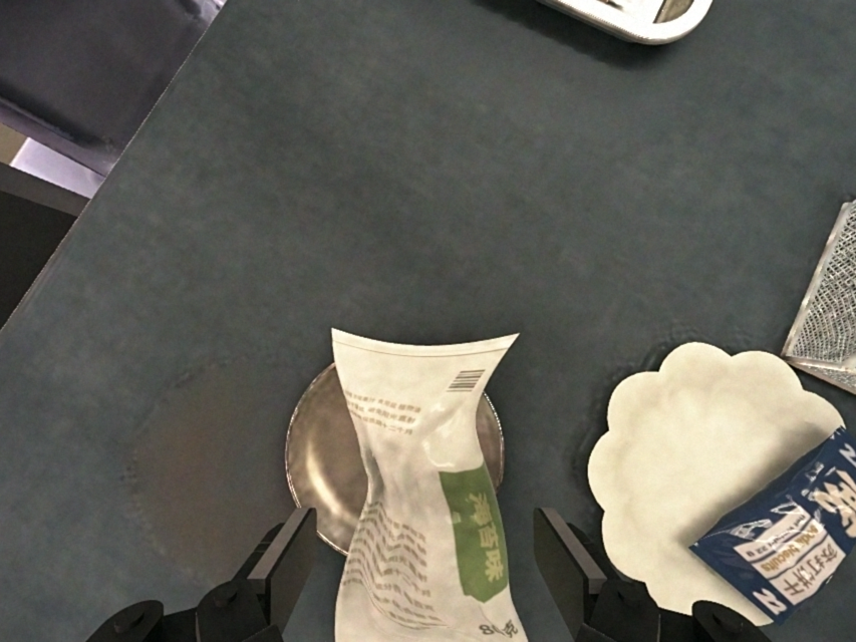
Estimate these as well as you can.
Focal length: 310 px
Estimate the sideways and vertical offset of the white bag at (437,561) from the gripper's line of sight. I need it in metres. Roughly is fine.
right: 0.01 meters; down: 0.03 meters

How far are the pincers' tips from the blue snack bag at (786,525) (metres)? Roughly is fine.
0.21 meters

How much should the end effector move right or left, up or down, and forward or back to get to point (513,178) (metres)? Roughly is fine.
right: 0.06 meters; up: 0.18 meters; forward: 0.08 meters

Does point (366,592) appear on the right-hand side relative to the gripper? True or false?
false

which way to nudge the arm for point (758,54), left or right
right

how far till the fingertips are even with the white bag at (437,561)
I need it in metres. Roughly is fine.
0.02 meters

How far does the hand need to go straight ahead to be even with point (366,592) (metres)? Roughly is fine.
0.05 meters

